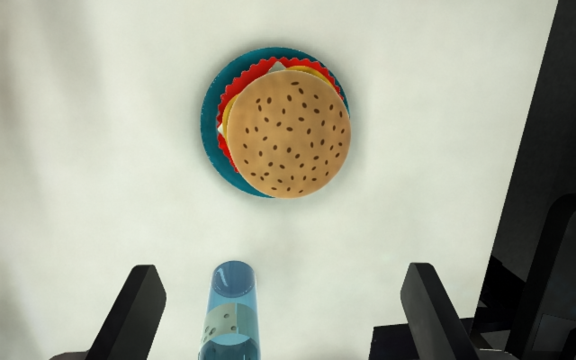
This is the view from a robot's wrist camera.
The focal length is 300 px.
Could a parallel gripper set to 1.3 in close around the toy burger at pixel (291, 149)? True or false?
false
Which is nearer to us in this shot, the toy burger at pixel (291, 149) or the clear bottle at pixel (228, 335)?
Going with the toy burger.
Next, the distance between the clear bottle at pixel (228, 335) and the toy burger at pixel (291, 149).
approx 0.111 m
